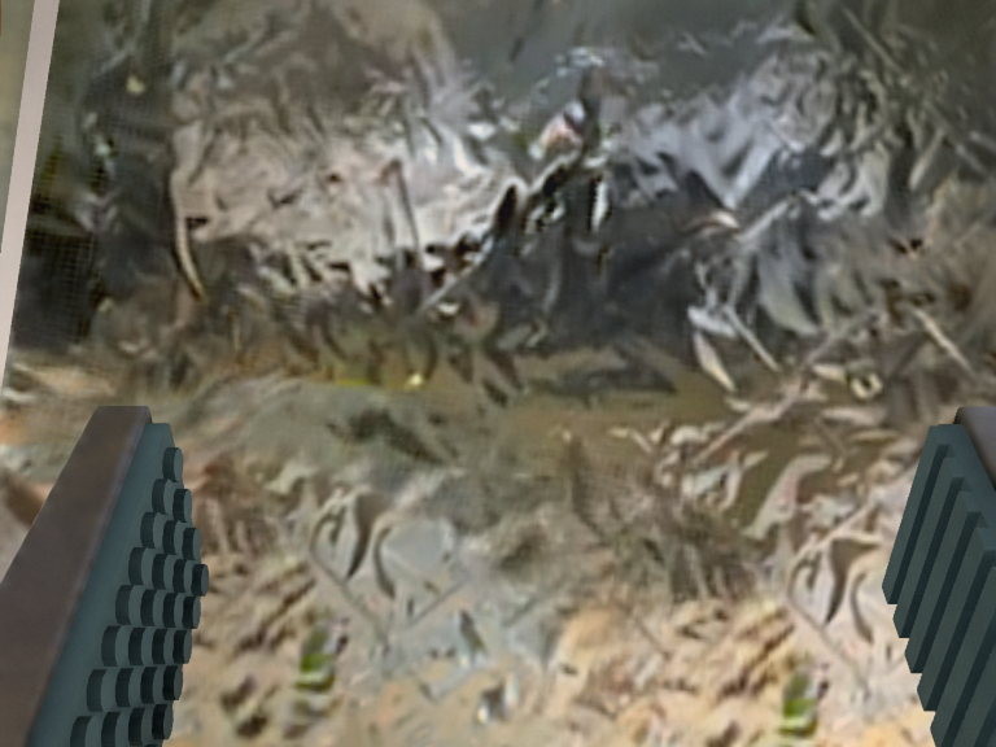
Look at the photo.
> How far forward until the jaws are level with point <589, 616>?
roughly 0.118 m
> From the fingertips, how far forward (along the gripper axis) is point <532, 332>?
roughly 0.170 m
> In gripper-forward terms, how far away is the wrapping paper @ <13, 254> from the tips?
roughly 0.182 m
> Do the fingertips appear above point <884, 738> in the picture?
yes
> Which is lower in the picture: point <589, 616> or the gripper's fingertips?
point <589, 616>
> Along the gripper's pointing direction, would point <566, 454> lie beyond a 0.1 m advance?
yes
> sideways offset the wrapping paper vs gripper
left: 0.137 m
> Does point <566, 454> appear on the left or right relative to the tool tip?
right
